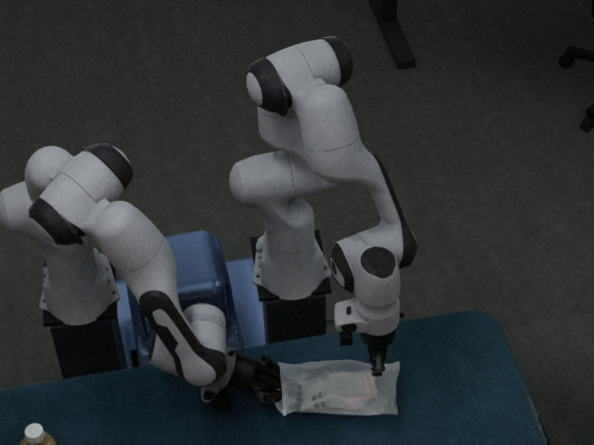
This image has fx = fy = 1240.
What's farther from the viewpoint: point (297, 281) or point (107, 160)?
point (297, 281)
What depth does the camera see the translucent zip bag seen at (322, 383) at (m)?
2.61 metres
Give the depth of point (271, 120) relative to the camera. In m, please.
2.54 metres
Could you tell me how far apart point (360, 290) and the translucent zip bag seen at (322, 383) really are (m)?
0.29 metres
Measure the straight-line distance from point (166, 393) to point (297, 281). In m, please.
0.40 metres
Compared with point (166, 393), is point (68, 211) closer to the camera?
yep
What is the direct line distance between point (68, 211) and point (75, 436) (m)?
0.59 metres
